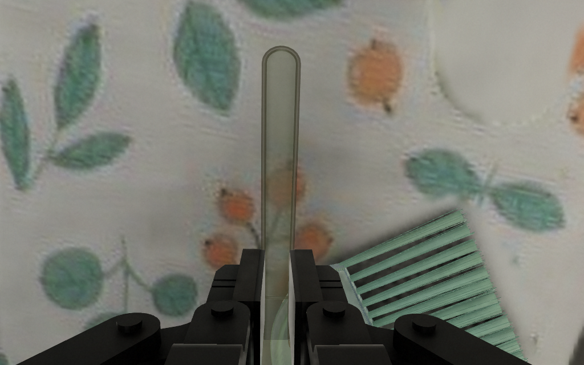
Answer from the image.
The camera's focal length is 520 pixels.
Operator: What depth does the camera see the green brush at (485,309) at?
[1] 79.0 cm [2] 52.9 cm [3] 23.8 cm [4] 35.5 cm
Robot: 3
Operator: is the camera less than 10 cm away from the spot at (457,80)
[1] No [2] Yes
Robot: 1
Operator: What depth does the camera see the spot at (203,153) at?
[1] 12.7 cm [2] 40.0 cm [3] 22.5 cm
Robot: 3
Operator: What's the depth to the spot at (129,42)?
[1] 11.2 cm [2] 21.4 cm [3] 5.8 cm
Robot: 2
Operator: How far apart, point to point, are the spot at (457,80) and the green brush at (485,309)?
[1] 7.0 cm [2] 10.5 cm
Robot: 2
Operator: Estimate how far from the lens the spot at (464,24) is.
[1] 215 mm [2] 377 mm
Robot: 1
